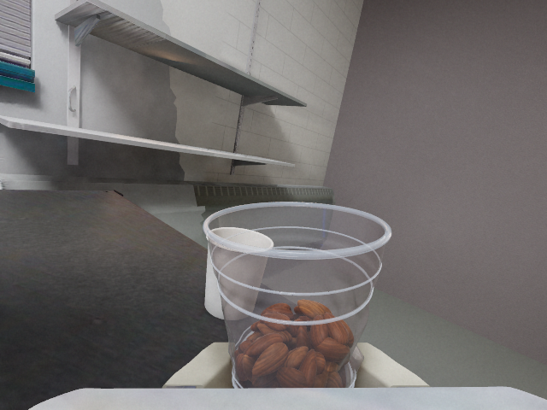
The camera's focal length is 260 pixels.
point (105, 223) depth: 53.9 cm
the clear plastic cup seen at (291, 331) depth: 10.7 cm
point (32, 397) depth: 18.9 cm
